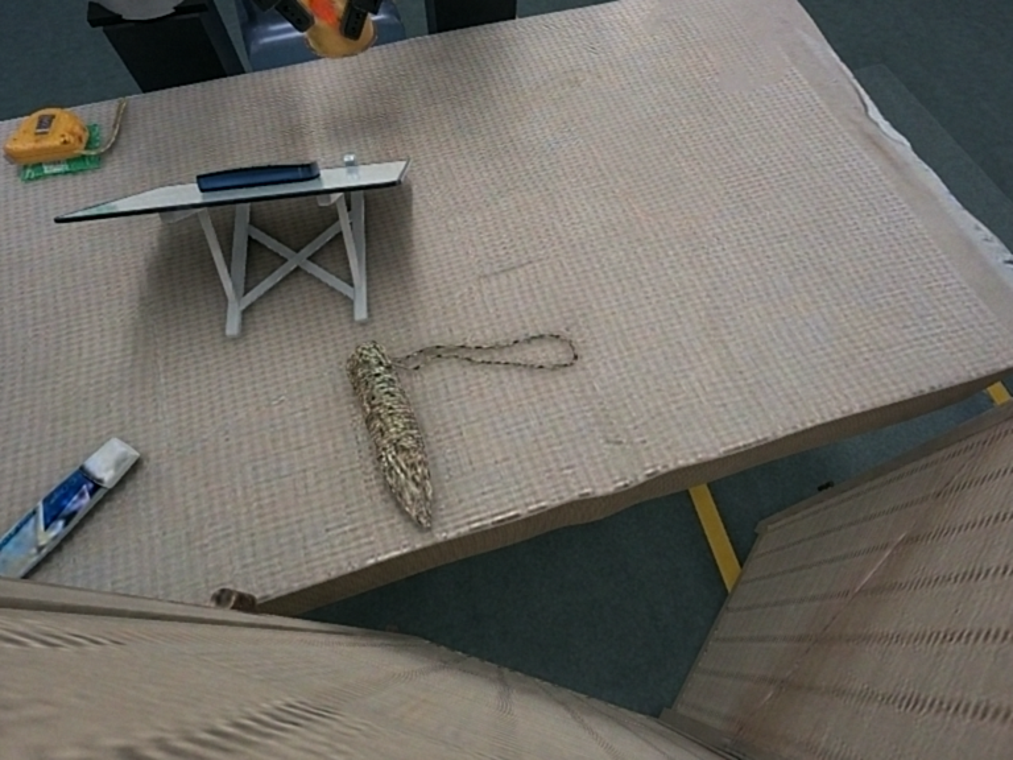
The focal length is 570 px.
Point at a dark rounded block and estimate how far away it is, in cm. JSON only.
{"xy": [248, 173], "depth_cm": 54.9}
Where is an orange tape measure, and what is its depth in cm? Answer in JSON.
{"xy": [57, 131], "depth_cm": 70.2}
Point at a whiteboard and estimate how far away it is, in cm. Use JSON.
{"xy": [124, 206], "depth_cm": 51.5}
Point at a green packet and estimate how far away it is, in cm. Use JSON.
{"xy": [70, 162], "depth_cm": 72.2}
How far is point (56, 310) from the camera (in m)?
0.637
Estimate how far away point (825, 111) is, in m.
0.781
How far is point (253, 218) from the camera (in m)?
0.695
